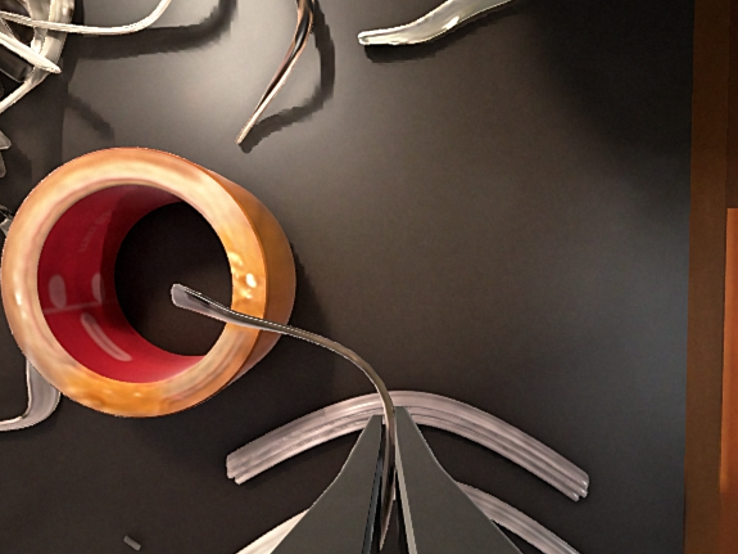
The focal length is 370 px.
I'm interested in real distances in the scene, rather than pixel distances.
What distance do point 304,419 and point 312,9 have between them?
0.605ft

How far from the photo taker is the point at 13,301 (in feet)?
0.476

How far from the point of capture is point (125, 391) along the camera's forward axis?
0.474 feet

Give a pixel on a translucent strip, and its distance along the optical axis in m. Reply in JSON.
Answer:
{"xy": [188, 298], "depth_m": 0.115}

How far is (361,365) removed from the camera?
0.343ft

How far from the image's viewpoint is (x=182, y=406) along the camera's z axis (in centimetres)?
14.3

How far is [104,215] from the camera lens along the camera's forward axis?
0.161 m

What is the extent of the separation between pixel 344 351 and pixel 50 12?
0.205 m

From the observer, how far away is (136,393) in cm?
14.4

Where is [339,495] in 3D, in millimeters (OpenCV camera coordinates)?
(-5, 41, 69)

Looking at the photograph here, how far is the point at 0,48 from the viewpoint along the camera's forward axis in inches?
7.00

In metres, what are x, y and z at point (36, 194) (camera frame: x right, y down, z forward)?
(-0.123, -0.030, 0.143)

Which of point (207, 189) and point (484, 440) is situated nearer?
point (207, 189)

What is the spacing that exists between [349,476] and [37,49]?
0.754 ft

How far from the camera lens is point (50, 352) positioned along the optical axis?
0.145 m

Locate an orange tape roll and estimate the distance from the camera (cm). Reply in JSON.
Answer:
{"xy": [77, 211], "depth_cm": 14.8}

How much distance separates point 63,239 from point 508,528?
23.5 cm
